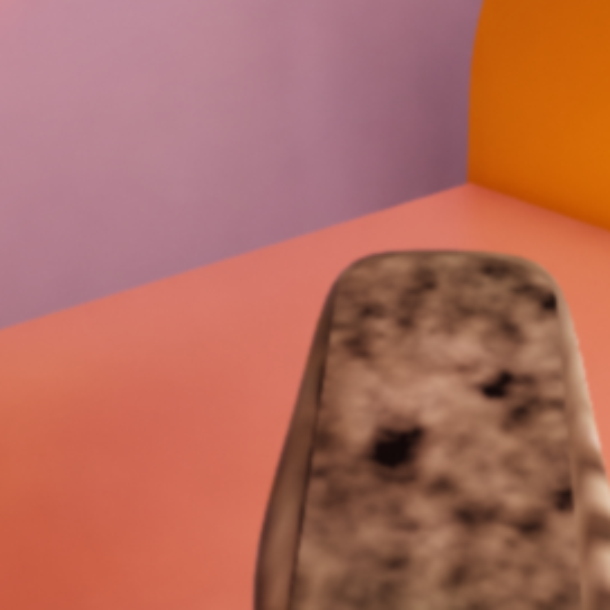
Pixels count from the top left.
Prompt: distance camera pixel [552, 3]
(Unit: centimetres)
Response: Close to 45.3 centimetres.

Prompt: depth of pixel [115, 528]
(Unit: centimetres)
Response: I'd estimate 30.5 centimetres.

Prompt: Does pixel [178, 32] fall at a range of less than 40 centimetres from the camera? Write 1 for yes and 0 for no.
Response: 0

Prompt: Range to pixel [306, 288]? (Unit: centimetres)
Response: 42.6 centimetres from the camera.

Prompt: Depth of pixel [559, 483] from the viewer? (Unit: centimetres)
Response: Its depth is about 14.8 centimetres.

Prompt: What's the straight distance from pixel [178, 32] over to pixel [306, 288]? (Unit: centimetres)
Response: It's about 15.7 centimetres.

